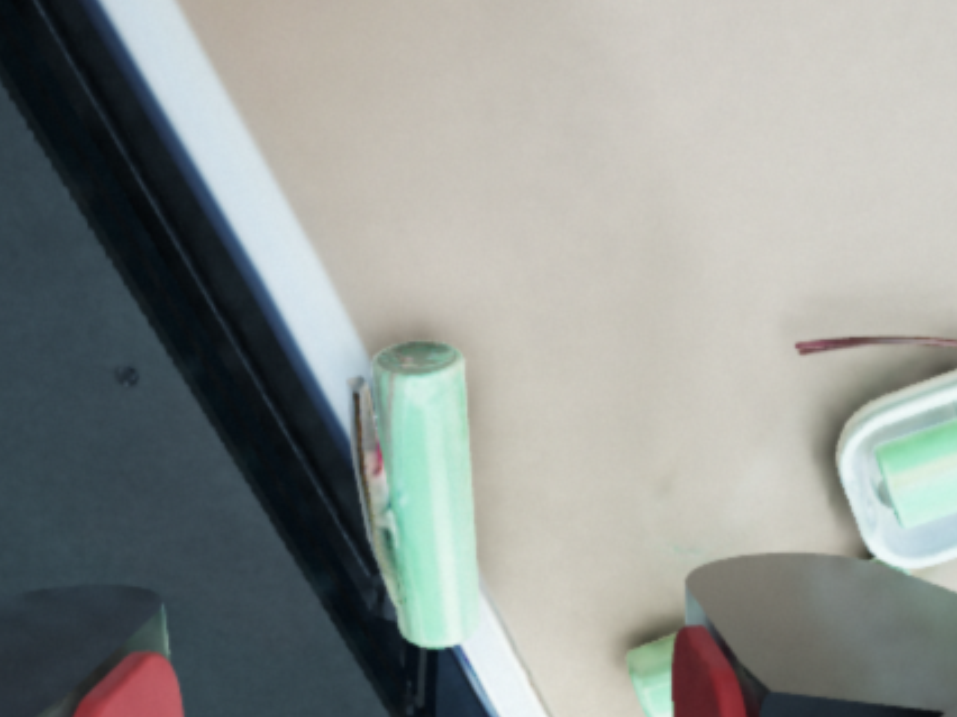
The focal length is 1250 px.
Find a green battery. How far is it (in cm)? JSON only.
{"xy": [423, 392], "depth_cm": 18.1}
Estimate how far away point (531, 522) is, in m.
0.21
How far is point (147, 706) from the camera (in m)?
0.14
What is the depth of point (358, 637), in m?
0.60
